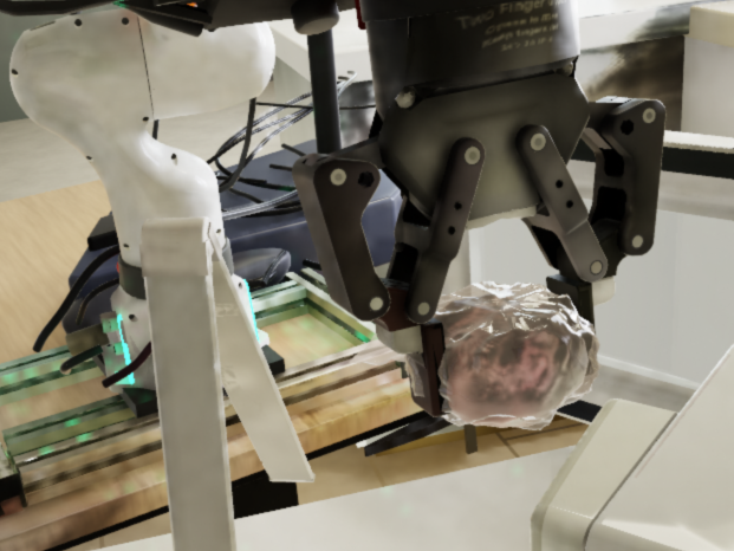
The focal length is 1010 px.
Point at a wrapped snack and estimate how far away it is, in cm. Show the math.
Pixel: (486, 382)
Edges: (443, 355), (596, 355)
Size in the image = 596 - 443 = 153 px
Real size: about 5.6 cm
Distance = focal length * real size / size in the image = 1010 * 5.6 / 153 = 37.0 cm
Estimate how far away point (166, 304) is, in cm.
50.8
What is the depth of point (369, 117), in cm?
202.7
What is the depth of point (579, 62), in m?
2.073
